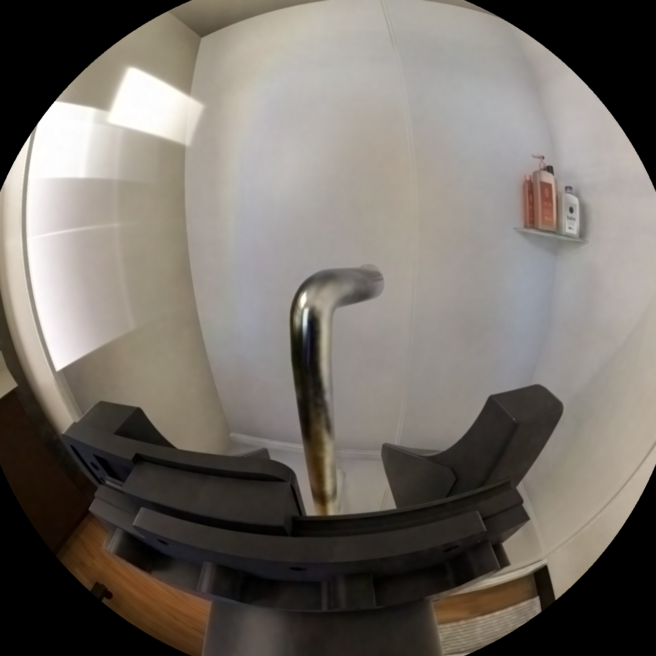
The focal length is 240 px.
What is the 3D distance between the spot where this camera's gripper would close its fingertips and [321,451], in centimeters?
2.2

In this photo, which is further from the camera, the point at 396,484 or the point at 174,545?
the point at 396,484

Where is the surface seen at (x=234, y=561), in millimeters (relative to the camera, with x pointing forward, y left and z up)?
(20, 12, -31)

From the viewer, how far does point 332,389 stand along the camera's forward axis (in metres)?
0.117

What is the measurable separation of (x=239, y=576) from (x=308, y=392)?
0.088 metres

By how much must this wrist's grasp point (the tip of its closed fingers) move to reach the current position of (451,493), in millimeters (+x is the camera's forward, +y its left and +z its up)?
(-85, -40, 29)

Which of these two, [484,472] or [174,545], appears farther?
[484,472]

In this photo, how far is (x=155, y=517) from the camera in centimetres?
2.1

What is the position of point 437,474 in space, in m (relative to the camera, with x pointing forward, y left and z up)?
(0.065, -0.036, -0.049)

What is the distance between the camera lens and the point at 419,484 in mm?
79

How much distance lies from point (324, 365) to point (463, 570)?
92 mm

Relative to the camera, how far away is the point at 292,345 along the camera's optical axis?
0.105 meters

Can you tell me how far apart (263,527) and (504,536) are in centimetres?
4.0

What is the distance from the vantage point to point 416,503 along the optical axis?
8.0 centimetres

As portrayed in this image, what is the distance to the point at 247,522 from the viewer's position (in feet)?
0.079

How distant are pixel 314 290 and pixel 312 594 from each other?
9.5 cm

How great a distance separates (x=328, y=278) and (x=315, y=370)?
0.040 metres

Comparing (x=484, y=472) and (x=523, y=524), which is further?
(x=484, y=472)

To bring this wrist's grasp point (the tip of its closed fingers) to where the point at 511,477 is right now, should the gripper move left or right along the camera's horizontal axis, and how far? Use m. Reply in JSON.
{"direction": "right", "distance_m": 0.052}

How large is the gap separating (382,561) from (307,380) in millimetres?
89

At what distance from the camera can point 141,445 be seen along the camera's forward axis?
1.28 inches

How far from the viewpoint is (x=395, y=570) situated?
22 mm

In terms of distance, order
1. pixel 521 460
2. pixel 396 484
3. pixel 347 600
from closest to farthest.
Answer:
pixel 347 600 → pixel 521 460 → pixel 396 484

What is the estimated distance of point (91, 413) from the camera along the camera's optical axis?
3.9 centimetres

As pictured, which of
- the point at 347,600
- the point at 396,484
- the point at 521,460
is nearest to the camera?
the point at 347,600

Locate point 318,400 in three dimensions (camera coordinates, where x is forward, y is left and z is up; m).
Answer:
(0.111, 0.005, -0.034)
